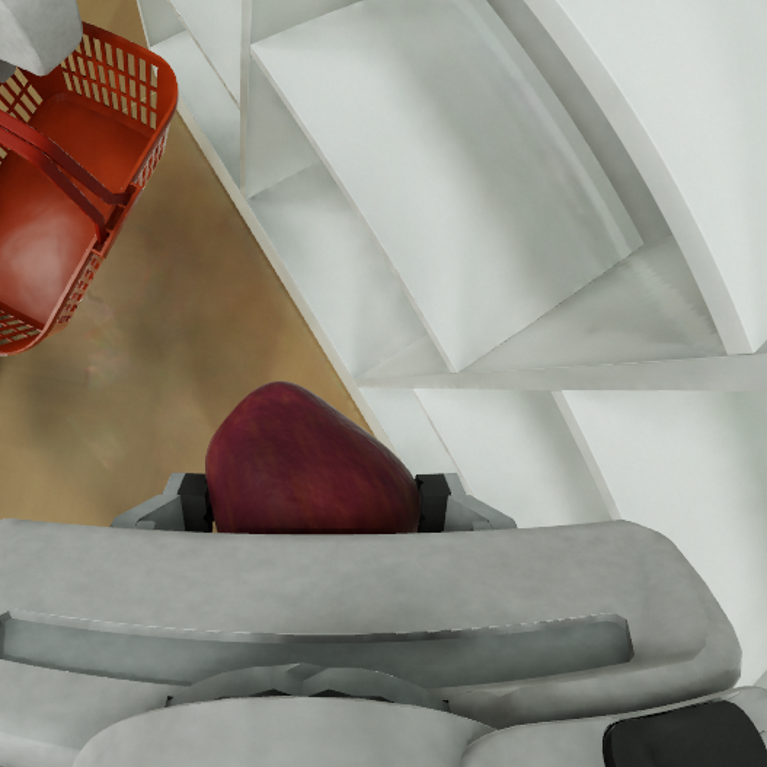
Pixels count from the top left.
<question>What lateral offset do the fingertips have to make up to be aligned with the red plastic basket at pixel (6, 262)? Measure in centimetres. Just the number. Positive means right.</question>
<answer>-26.0</answer>
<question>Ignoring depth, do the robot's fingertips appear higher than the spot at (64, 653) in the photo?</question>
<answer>yes</answer>
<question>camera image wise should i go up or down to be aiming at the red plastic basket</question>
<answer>up</answer>
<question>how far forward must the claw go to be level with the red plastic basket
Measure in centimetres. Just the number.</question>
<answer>25.1</answer>
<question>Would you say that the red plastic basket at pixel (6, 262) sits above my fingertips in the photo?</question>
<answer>yes</answer>
